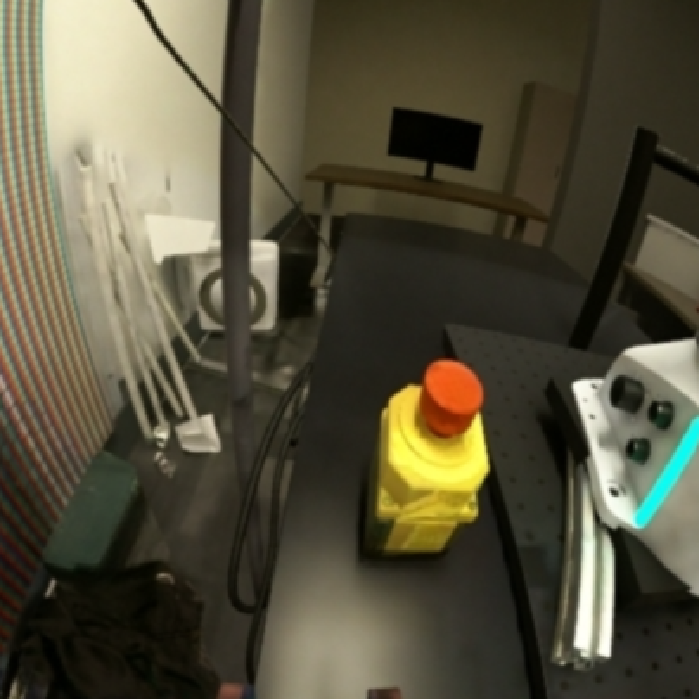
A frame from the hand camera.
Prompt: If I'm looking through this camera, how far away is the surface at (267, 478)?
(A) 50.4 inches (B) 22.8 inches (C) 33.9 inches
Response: (A)

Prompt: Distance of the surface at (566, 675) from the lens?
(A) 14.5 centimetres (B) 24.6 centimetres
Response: (A)

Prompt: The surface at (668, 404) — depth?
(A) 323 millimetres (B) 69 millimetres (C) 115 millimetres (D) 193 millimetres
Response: (D)

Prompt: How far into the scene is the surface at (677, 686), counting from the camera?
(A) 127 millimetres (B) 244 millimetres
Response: (A)

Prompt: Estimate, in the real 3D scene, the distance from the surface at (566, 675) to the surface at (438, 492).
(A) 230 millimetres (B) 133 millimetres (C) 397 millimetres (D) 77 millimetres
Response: (B)

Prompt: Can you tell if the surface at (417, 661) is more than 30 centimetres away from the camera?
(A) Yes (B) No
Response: (B)

